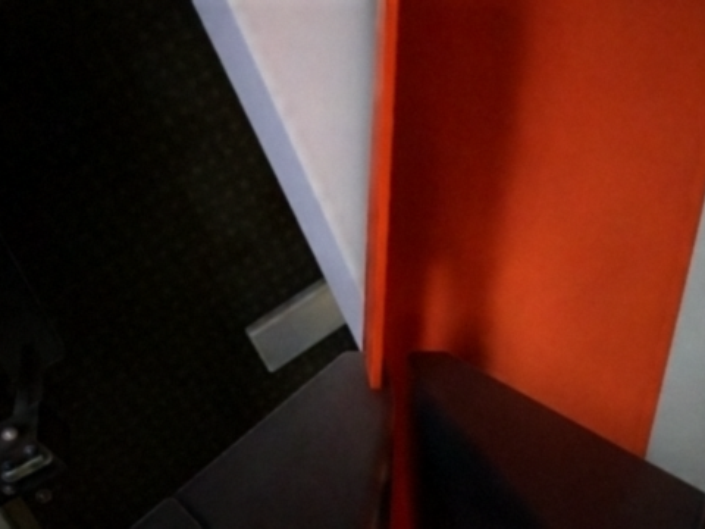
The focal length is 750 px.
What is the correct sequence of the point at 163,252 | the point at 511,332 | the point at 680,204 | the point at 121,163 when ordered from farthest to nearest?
the point at 163,252
the point at 121,163
the point at 511,332
the point at 680,204

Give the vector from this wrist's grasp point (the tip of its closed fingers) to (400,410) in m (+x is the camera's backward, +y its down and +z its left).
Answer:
(-0.019, 0.006, -0.001)

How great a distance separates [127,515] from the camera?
49.35 inches

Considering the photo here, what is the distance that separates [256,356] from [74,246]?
353 mm

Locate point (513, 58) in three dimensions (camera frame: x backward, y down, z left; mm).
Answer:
(-63, -17, -13)

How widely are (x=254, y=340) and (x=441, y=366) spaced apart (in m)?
1.13

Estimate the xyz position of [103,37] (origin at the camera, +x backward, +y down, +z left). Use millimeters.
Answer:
(-939, -284, 312)

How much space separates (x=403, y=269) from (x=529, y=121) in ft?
0.10

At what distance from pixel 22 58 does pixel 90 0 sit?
10.7 centimetres

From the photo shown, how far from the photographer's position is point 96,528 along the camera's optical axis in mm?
1237

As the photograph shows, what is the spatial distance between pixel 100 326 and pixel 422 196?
42.79 inches

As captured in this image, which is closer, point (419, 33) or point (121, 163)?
point (419, 33)

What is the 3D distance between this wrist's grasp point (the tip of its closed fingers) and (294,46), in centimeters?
4.0

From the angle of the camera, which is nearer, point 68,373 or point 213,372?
point 68,373

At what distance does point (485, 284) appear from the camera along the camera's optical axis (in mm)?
72

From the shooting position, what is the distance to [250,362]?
123.8 cm

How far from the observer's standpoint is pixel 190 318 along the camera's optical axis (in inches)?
45.48

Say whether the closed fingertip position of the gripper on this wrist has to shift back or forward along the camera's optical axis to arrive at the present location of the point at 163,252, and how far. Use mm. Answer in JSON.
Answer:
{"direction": "forward", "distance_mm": 1016}

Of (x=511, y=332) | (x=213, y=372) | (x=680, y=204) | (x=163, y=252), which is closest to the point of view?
(x=680, y=204)

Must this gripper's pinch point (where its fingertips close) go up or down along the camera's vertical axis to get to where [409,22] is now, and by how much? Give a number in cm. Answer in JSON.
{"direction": "up", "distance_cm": 3.6}

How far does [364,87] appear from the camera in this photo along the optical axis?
92 millimetres

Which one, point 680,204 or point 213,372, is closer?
point 680,204

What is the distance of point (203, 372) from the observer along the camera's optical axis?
1206 mm

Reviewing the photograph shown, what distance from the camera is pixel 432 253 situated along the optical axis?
0.08 meters

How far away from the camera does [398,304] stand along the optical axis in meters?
0.09

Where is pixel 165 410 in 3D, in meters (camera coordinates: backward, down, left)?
(-1.203, 0.234, 0.300)

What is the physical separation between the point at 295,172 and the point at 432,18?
0.03 metres
